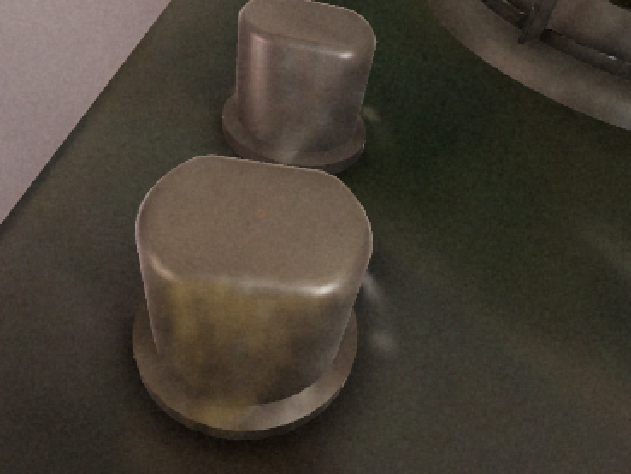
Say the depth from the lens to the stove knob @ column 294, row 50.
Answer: 5.1 inches.
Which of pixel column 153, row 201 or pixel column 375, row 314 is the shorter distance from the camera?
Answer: Pixel column 153, row 201.
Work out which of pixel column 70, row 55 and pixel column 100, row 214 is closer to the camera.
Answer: Pixel column 100, row 214.
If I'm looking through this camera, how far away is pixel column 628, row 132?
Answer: 8.1 inches.
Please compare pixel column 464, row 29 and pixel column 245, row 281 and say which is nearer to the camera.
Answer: Pixel column 245, row 281.
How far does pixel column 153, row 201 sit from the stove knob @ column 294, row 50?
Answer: 2.7 inches.
